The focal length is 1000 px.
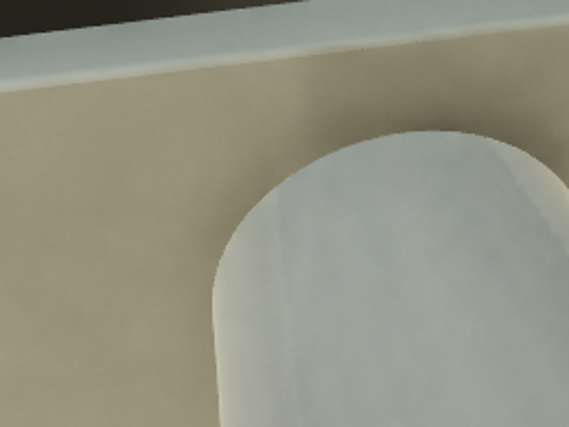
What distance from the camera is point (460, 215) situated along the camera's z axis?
0.155 metres

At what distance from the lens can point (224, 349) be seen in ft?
0.560

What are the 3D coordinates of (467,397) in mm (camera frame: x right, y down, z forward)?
(22, 22, 125)

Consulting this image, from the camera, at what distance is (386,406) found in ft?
0.422

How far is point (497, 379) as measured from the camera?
12.6 centimetres

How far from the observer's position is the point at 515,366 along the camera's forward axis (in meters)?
0.128

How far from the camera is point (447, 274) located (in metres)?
0.144

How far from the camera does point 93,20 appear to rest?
223 millimetres

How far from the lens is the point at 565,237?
0.515 ft

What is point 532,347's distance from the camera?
0.430ft

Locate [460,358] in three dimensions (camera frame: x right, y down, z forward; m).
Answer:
(0.022, 0.018, 0.131)
